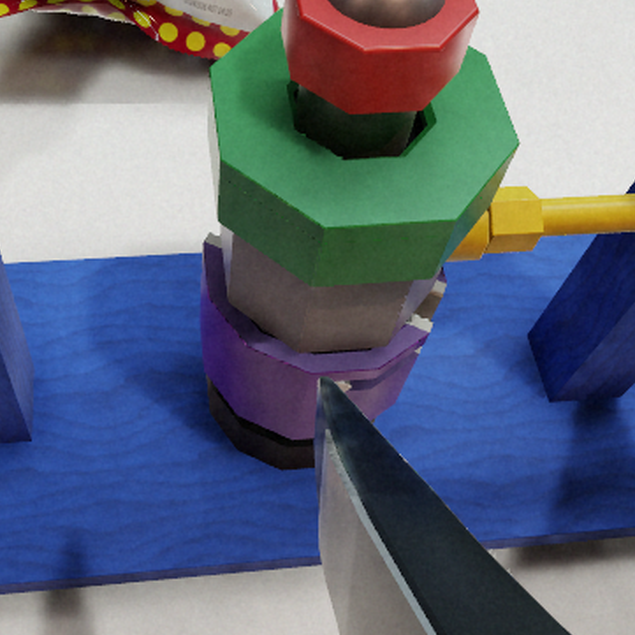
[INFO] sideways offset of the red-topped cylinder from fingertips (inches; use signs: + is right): 1.9
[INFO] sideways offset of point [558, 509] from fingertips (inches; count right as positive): 5.2
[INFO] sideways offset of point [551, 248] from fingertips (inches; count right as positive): 6.3
